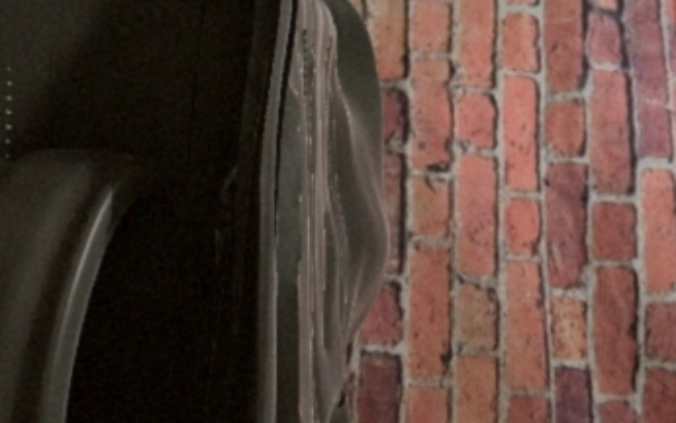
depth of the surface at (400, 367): 77.7 cm.
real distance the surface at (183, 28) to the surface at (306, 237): 5.6 cm.
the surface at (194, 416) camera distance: 10.6 cm.
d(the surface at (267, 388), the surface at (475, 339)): 73.7 cm.
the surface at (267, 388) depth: 9.2 cm.
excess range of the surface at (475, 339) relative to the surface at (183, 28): 67.0 cm.
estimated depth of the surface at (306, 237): 13.4 cm.
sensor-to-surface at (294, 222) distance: 11.1 cm.
